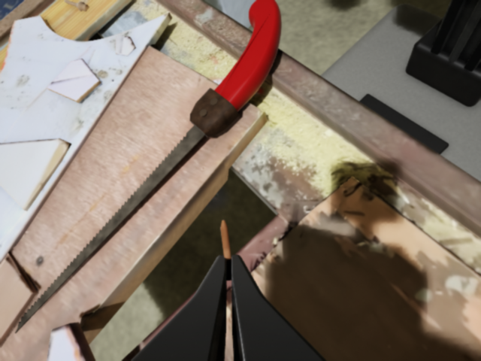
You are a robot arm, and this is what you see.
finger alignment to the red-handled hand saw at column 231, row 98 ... 2 mm right, 34 mm up
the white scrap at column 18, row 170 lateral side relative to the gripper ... left
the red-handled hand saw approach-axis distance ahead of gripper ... 163 mm
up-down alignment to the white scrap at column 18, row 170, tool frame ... 42 mm down
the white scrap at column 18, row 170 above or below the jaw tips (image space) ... above
